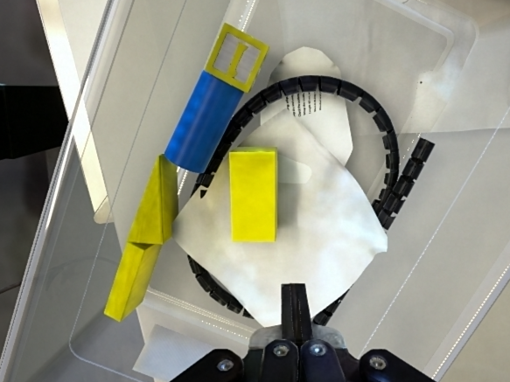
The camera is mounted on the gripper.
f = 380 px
- How far should the end effector advance along its axis to be level with the letter block at pixel [228, 52]?
A) 5 in
B) 9 in
C) 3 in
D) 2 in
- C)
- the move, not forward, that aims the claw at the black segmented tube at pixel [221, 150]?
A) 2 in to the right, 2 in up
B) 2 in to the right, 2 in down
C) 2 in to the left, 2 in down
D) 2 in to the left, 2 in up
- D)
- how far till the fingertips are even with the spot at [245, 121]
A) 6 in
B) 10 in
C) 4 in
- C)
- Relative distance to fingertips: is the blue cylinder block at pixel [198, 135] or the yellow rectangular block at pixel [133, 295] closer?
A) the yellow rectangular block
B) the blue cylinder block
- B)
